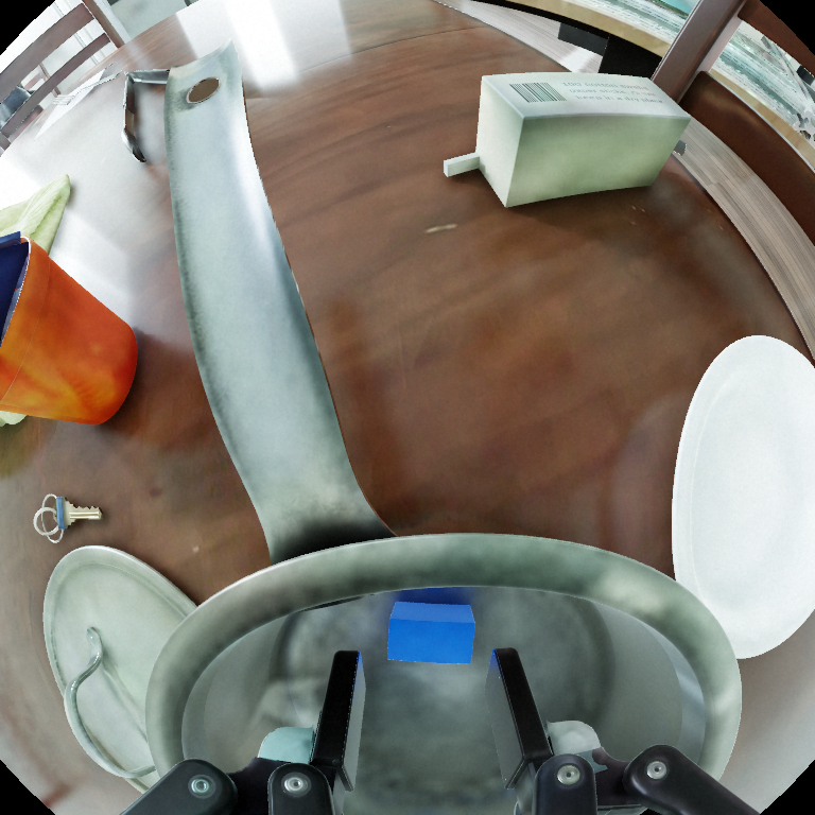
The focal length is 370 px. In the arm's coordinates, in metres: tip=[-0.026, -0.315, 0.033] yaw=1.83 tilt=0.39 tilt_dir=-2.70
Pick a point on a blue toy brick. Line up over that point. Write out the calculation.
Blue toy brick: at (405, 640)
Going straight down, the gripper lands at: (426, 645)
Offset right in the picture: about -0.007 m
Offset up in the picture: about 0.001 m
Picture right, in the arm's axes = (cos(yaw), sin(yaw)) = (cos(1.83), sin(1.83)) = (-0.256, 0.967)
Picture up, in the arm's axes = (-sin(yaw), cos(yaw)) = (-0.967, -0.256)
Move = offset right * picture right + offset up * picture up = -0.007 * (-0.256, 0.967) + 0.001 * (-0.967, -0.256) = (0.001, -0.007) m
Goal = tip + move = (-0.026, -0.315) + (0.001, -0.007) = (-0.025, -0.322) m
Length of the move = sqrt(0.001^2 + (-0.007)^2) = 0.007 m
Already lined up (within 0.02 m)? 0.007 < 0.02, so yes
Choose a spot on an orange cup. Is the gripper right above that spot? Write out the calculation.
Orange cup: at (65, 361)
Going straight down, the gripper lands at: (426, 645)
Offset right in the picture: about -0.147 m
Offset up in the picture: about 0.095 m
Picture right, in the arm's axes = (cos(yaw), sin(yaw)) = (cos(1.83), sin(1.83)) = (-0.256, 0.967)
Picture up, in the arm's axes = (-sin(yaw), cos(yaw)) = (-0.967, -0.256)
Move = offset right * picture right + offset up * picture up = -0.147 * (-0.256, 0.967) + 0.095 * (-0.967, -0.256) = (-0.054, -0.166) m
Goal = tip + move = (-0.026, -0.315) + (-0.054, -0.166) = (-0.080, -0.481) m
Length of the move = sqrt((-0.054)^2 + (-0.166)^2) = 0.175 m
Lined up (within 0.02 m)? 0.175 >= 0.02, so no
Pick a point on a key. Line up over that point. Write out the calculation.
Key: at (63, 519)
Going straight down, the gripper lands at: (426, 645)
Offset right in the picture: about -0.206 m
Offset up in the picture: about 0.019 m
Picture right, in the arm's axes = (cos(yaw), sin(yaw)) = (cos(1.83), sin(1.83)) = (-0.256, 0.967)
Picture up, in the arm's axes = (-sin(yaw), cos(yaw)) = (-0.967, -0.256)
Move = offset right * picture right + offset up * picture up = -0.206 * (-0.256, 0.967) + 0.019 * (-0.967, -0.256) = (0.034, -0.204) m
Goal = tip + move = (-0.026, -0.315) + (0.034, -0.204) = (0.008, -0.519) m
Length of the move = sqrt(0.034^2 + (-0.204)^2) = 0.207 m
Already lined up (within 0.02 m)? 0.207 >= 0.02, so no
